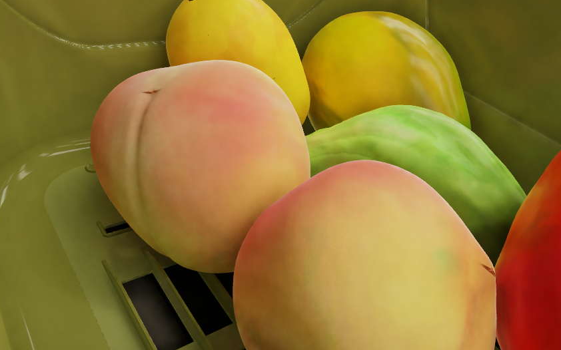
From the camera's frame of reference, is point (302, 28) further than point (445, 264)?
Yes

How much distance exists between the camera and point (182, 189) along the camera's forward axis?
0.477 feet

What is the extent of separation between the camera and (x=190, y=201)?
145 mm

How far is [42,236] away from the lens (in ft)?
0.62

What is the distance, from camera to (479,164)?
17.3 cm

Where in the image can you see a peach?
(397, 264)

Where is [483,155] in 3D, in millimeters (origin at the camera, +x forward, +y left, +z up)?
(176, -79, 7)

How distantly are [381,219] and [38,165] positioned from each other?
0.18m

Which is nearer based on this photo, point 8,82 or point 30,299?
point 30,299

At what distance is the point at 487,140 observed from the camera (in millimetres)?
255

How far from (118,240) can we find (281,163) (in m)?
0.09

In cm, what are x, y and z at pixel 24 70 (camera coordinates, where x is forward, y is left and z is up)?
(20.5, 11.4, 4.6)

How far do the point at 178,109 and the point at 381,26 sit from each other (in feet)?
0.46

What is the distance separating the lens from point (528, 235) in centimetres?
12.5

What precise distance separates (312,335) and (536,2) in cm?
21.0

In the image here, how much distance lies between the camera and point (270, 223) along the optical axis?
4.81 inches

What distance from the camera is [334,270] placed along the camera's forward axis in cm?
10.0

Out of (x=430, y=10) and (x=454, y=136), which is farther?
(x=430, y=10)
